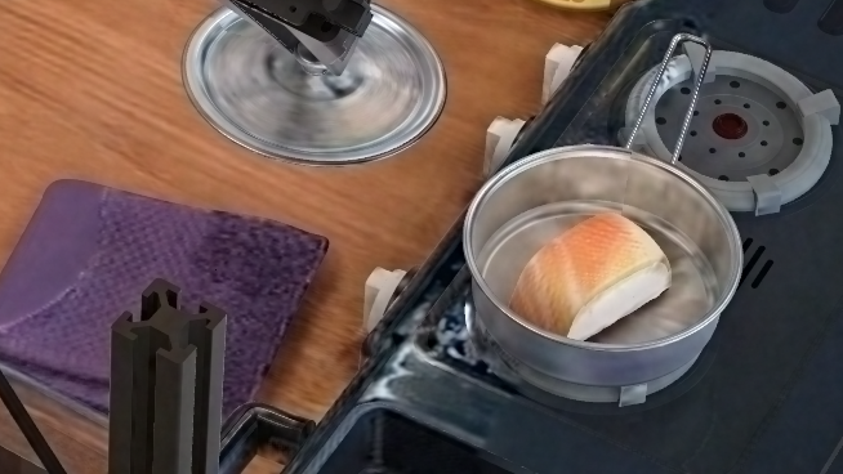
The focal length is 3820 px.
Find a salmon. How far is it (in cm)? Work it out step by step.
Position in the image: (623, 255)
Edge pixels: (559, 235), (612, 323)
Size in the image = sqrt((612 - 559)^2 + (323 - 235)^2) = 103 px
Real size: about 3.6 cm
Distance from the camera = focal length * real size / size in the image = 3820 * 3.6 / 103 = 133.5 cm
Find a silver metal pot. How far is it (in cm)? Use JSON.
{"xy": [682, 232], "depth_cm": 137.5}
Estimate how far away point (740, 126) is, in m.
1.431
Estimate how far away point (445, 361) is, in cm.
134.5
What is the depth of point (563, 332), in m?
1.324
